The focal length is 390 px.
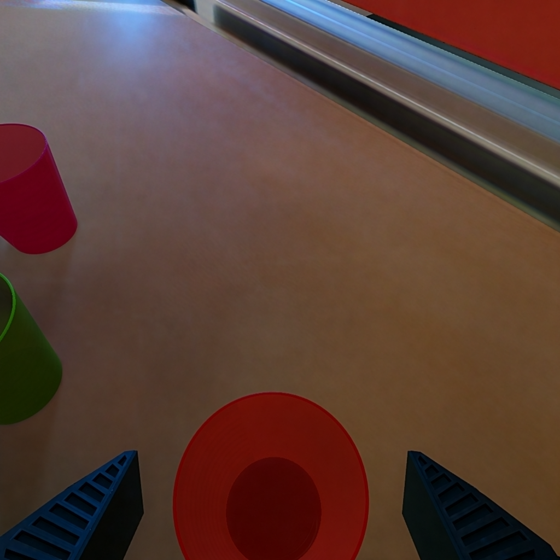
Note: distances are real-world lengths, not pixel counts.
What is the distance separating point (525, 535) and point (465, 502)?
0.63 inches

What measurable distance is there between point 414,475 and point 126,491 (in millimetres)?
96

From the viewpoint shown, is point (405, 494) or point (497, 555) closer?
point (497, 555)

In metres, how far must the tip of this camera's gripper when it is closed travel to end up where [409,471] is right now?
0.05

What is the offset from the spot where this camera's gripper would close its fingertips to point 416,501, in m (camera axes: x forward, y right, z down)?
(-0.030, 0.048, 0.005)

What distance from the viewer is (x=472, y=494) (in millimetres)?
118

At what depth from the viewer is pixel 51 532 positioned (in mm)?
106

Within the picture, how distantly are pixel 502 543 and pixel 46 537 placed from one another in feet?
0.40

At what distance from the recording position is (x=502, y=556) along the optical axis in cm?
9.8

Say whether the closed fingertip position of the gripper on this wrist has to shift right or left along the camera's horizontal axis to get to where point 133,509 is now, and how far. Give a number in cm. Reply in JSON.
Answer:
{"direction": "left", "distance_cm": 4.8}

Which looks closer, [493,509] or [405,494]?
[493,509]

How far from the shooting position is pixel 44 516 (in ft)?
0.36

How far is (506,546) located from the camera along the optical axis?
103 mm

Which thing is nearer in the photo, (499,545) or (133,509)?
(499,545)

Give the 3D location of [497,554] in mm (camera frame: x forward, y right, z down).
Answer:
(99, 56, 71)

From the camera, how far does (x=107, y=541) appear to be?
0.374 ft

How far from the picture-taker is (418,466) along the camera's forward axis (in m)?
0.13

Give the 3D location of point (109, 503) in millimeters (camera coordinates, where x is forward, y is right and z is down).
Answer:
(115, -51, 67)

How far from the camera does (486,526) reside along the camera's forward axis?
0.11 meters

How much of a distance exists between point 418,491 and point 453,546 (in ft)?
0.08

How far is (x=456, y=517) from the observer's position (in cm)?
11.0

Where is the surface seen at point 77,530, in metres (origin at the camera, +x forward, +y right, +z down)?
(0.106, -0.056, 0.069)

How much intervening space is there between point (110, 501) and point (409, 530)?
10.0 centimetres
